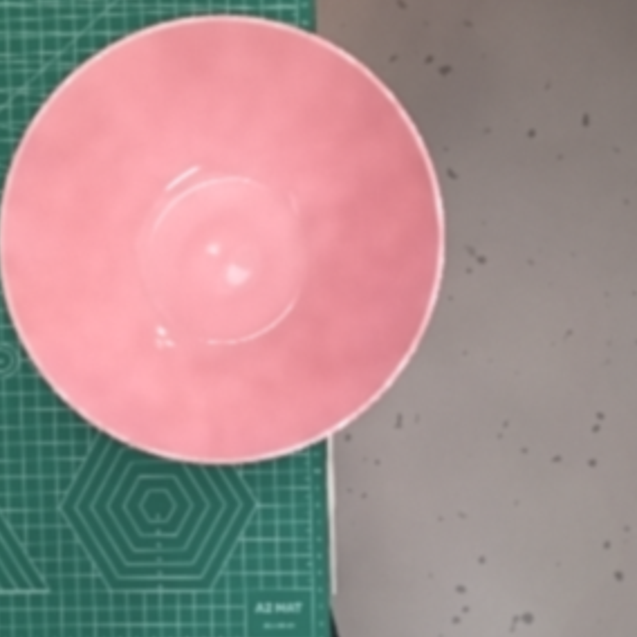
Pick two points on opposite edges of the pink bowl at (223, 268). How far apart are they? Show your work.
Physical span ≈ 20.6 cm
Opposite edges: (220, 15), (220, 463)
Span in pixels = 463 − 15 = 448 px
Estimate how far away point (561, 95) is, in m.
1.153
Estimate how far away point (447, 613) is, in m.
1.184
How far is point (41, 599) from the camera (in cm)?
42.6
